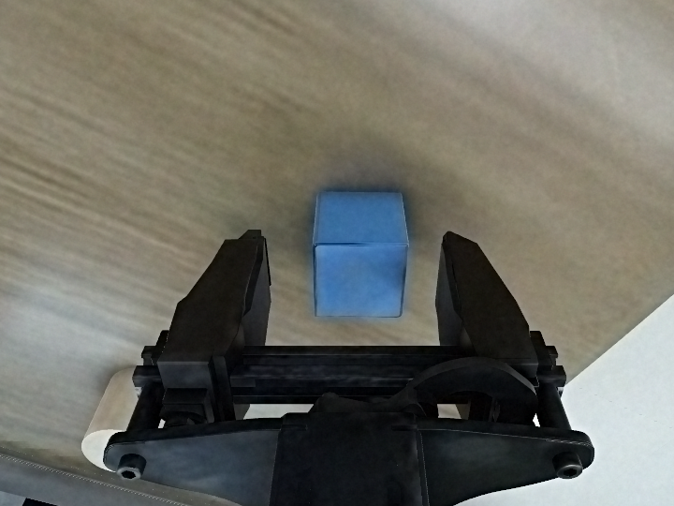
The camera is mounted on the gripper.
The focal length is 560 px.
the camera and the blue cube at (345, 235) less than 10 inches apart?

yes

Depth reading at the point at (560, 160)?

approx. 7.0 inches

Let me know the depth of the point at (476, 227).

approx. 7.6 inches

So how far away from us is the point at (568, 253) in this picture?

approx. 7.8 inches

